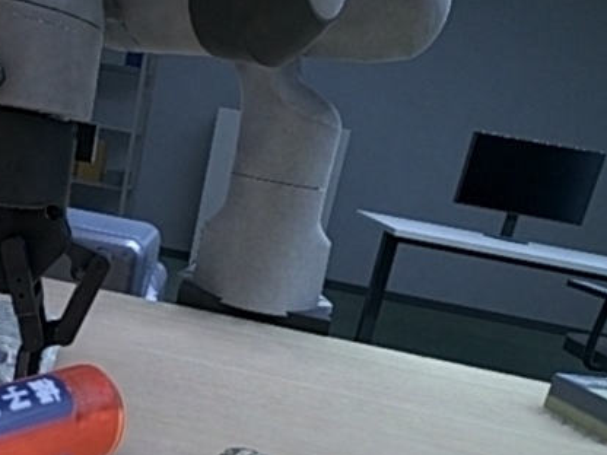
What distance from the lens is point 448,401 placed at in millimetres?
513

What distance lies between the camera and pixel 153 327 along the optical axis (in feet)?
1.637

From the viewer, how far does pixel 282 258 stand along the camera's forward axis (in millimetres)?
600

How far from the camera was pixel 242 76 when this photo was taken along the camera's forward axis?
608 mm

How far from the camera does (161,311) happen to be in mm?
552

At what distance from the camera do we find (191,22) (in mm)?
288

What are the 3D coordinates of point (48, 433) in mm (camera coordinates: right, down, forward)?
(-115, 94, 218)

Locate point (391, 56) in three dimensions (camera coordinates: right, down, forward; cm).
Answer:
(7.5, -16.9, 60.1)

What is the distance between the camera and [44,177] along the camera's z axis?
0.255 meters

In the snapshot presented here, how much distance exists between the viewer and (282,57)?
1.006ft

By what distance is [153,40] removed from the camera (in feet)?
1.036
